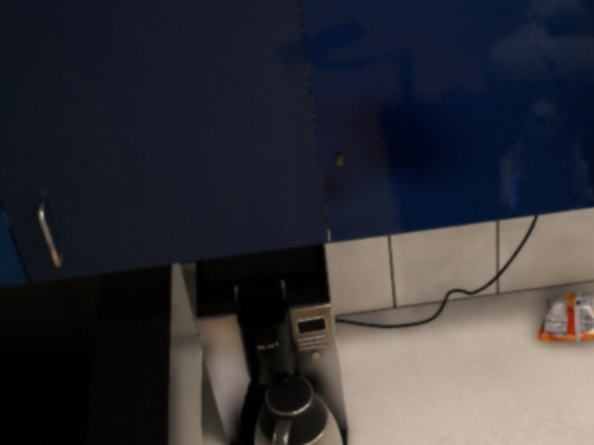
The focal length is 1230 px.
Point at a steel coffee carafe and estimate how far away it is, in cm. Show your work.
Location: (285, 442)
Endpoints: (256, 431), (339, 431)
Apparent size = 339 - 256 = 83 px
Real size ≈ 14.0 cm
Distance from the camera = focal length × real size / apparent size = 1230 × 14.0 / 83 = 207.5 cm
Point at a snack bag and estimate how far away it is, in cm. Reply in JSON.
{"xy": [584, 321], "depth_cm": 227.7}
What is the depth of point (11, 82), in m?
1.510
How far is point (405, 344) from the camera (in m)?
2.323
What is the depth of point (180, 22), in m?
1.474
